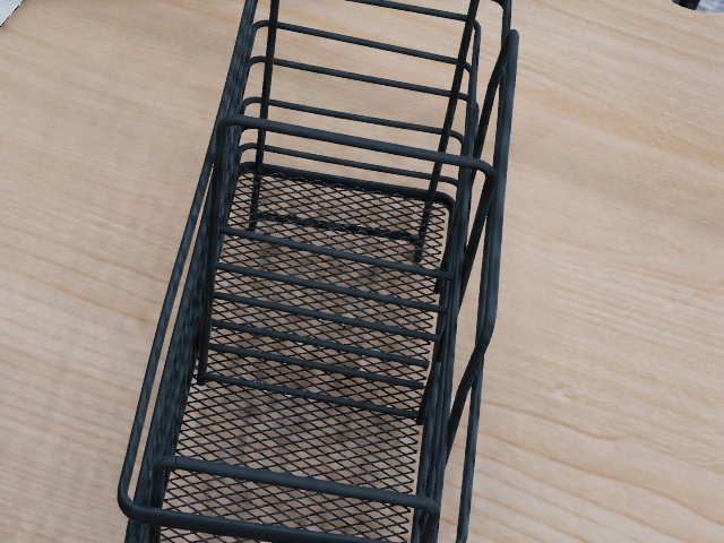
pixel x=602, y=410 camera depth - 563 millimetres
depth at the black wire cutlery basket at x=451, y=281 - 459 millimetres
pixel x=644, y=194 distance from lens - 632 millimetres
pixel x=462, y=163 depth - 421 millimetres
depth to pixel x=574, y=509 - 536 millimetres
sensor-to-pixel x=165, y=0 distance - 668 millimetres
distance from the black wire cutlery basket at x=451, y=281 to pixel x=165, y=0 - 260 millimetres
pixel x=442, y=316 camera depth - 499 millimetres
